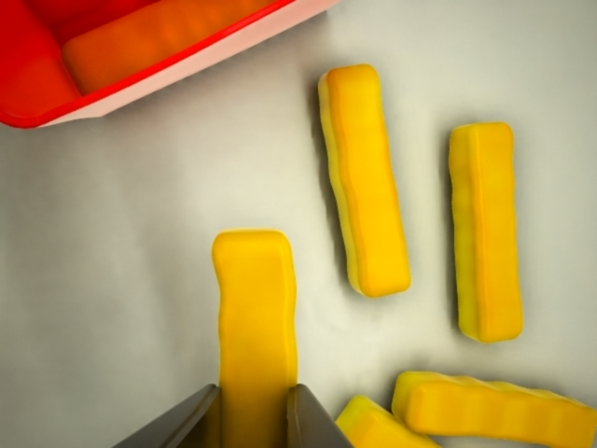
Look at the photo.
The distance separating the surface at (339, 14) and the yellow fry at pixel (482, 412) is roughly 100 millimetres.
The distance separating the surface at (60, 270) and the surface at (474, 297) is roughly 95 millimetres.
The distance separating the surface at (485, 90) and the surface at (485, 17) is roughly 18 millimetres.
The distance separating the surface at (534, 371) and the surface at (211, 115) is roughly 106 millimetres.
